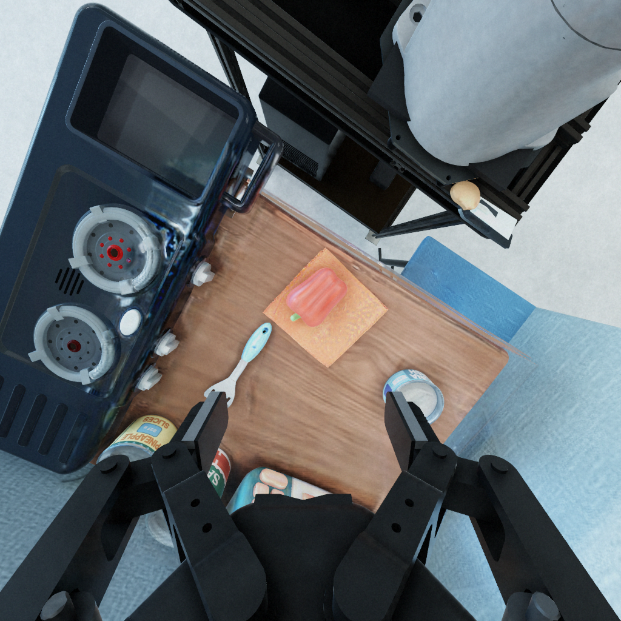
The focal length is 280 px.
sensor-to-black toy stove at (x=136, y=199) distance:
10.4 inches
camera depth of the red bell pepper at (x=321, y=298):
11.4 inches
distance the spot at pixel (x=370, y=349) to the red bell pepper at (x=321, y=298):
4.2 inches
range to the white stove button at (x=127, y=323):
11.3 inches
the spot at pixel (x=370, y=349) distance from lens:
13.7 inches
